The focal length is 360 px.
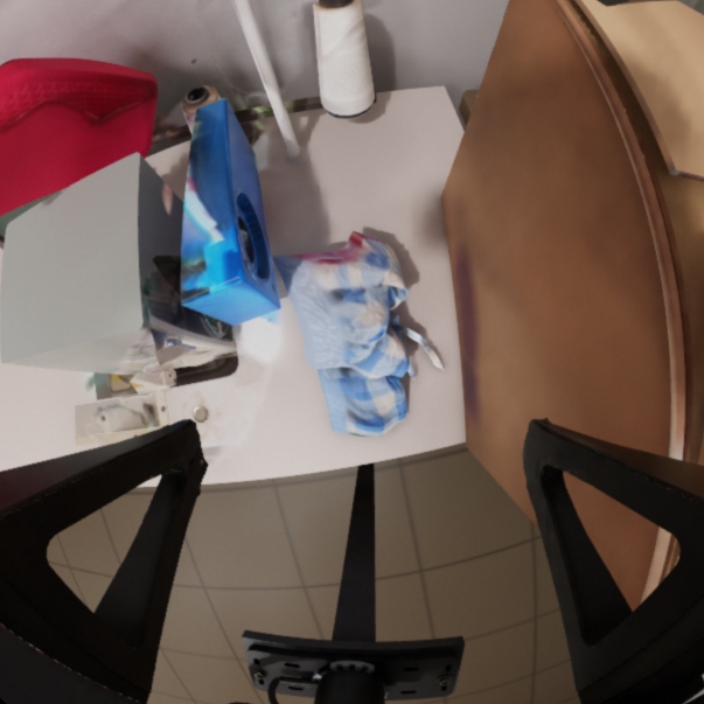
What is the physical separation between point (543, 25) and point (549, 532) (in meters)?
0.225

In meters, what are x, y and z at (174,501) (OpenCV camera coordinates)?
(-0.044, 0.038, 0.077)

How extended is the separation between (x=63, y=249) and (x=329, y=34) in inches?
13.63

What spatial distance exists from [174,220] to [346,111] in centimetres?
25.6

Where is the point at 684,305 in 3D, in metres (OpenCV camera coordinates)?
(0.114, -0.013, 0.084)

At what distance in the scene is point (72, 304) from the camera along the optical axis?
0.251m

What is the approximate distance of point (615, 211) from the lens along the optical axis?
0.371 ft

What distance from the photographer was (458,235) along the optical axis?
391 mm

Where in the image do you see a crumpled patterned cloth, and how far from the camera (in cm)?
(335,305), 35.9 cm

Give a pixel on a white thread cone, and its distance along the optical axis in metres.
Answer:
[335, 41], 0.275 metres

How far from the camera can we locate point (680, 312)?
8.2cm

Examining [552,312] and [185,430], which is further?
[552,312]

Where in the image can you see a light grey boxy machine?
(186, 274)

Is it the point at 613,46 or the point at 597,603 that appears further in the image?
the point at 613,46

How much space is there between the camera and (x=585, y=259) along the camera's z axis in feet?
0.479

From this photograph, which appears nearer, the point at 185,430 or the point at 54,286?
the point at 185,430

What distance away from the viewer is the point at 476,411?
0.382 meters

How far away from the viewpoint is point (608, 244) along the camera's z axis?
0.406 ft

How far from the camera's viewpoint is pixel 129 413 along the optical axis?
469 mm

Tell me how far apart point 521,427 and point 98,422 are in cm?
58.6
